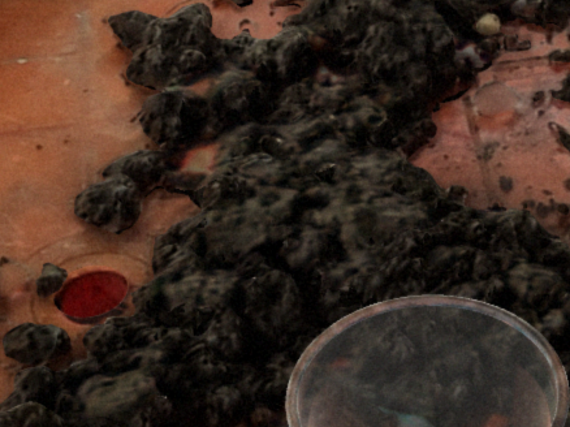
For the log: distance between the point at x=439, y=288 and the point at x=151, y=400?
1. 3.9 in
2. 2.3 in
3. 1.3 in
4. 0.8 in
1
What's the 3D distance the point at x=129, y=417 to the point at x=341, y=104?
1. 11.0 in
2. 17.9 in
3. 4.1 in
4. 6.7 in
4
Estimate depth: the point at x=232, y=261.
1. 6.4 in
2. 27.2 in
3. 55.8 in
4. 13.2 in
2
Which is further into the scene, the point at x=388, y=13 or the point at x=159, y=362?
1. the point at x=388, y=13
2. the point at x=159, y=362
1
